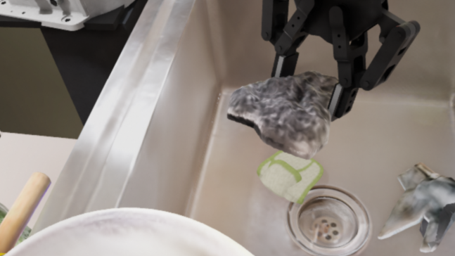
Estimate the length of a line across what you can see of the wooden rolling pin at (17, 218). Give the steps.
Real span ≈ 3.4 cm
Opposite edges: (7, 212), (27, 224)
Span in the image = √((27 - 7)² + (224 - 212)²) = 23 px
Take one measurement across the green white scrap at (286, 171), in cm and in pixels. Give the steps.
Real span ≈ 7.8 cm
Opposite edges: (268, 158), (310, 188)
Span in the image = √((310 - 268)² + (188 - 158)²) = 52 px
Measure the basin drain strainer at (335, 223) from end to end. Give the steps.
Real span ≈ 8.4 cm
Opposite edges: (297, 223), (357, 223)
Span in the image = 357 - 297 = 60 px
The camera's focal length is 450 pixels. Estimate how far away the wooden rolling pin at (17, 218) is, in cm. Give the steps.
Distance from the camera = focal length × real span / span in the image = 450 × 3.4 / 23 = 66.5 cm
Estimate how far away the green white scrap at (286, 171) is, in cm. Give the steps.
Distance from the camera = focal length × real span / span in the image = 450 × 7.8 / 52 = 67.5 cm
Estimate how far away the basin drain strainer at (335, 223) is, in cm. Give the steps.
Distance from the camera = focal length × real span / span in the image = 450 × 8.4 / 60 = 63.0 cm
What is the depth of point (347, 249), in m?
0.63
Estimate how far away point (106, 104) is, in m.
0.51
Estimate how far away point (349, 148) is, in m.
0.73
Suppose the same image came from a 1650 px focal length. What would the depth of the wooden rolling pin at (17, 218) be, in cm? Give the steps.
Distance from the camera = focal length × real span / span in the image = 1650 × 3.4 / 23 = 243.9 cm
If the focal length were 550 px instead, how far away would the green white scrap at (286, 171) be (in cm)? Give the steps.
Distance from the camera = focal length × real span / span in the image = 550 × 7.8 / 52 = 82.5 cm
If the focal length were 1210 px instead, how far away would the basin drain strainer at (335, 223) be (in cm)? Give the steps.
Distance from the camera = focal length × real span / span in the image = 1210 × 8.4 / 60 = 169.4 cm
